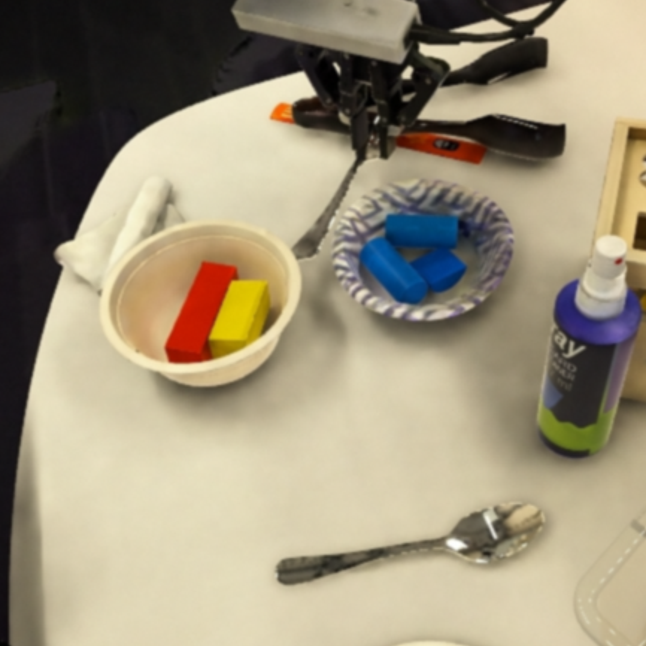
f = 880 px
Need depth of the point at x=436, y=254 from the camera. 72.3 cm
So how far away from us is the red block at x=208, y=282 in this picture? 70.0 cm
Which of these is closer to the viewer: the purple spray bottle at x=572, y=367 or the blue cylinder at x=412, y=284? the purple spray bottle
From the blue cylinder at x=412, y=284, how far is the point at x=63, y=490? 30.4 cm
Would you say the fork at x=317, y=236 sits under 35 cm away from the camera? no
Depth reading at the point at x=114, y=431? 66.8 cm
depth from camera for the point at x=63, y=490 64.1 cm
